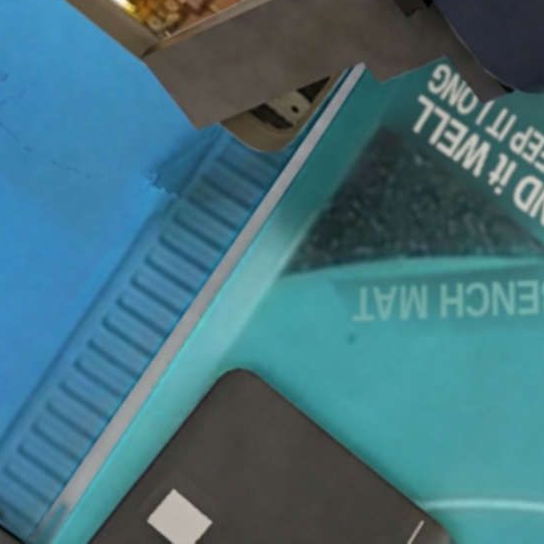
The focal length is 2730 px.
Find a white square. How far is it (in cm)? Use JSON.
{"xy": [176, 520], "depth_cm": 69.9}
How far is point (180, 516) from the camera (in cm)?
69.9
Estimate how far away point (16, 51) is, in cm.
72.6
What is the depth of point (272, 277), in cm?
72.2
